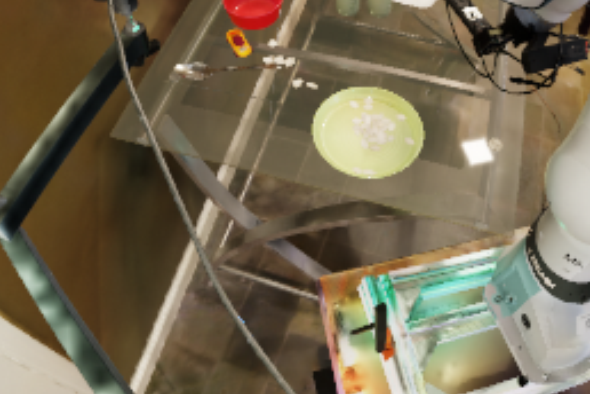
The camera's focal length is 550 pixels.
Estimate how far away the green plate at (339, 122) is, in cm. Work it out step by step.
Actual size ≈ 18.5 cm
Opposite edges: (313, 132), (423, 132)
Apparent size = 423 - 313 = 110 px
Distance from the camera = focal length * actual size / apparent size = 550 * 18.5 / 110 = 92.5 cm
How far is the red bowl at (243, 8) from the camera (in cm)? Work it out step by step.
Actual size ≈ 11.8 cm
Opposite edges: (224, 4), (281, 4)
Apparent size = 281 - 224 = 57 px
Distance from the camera = focal length * actual size / apparent size = 550 * 11.8 / 57 = 113.9 cm
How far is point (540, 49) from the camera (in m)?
0.78
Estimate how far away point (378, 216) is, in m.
0.92
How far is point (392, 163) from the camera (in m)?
0.87
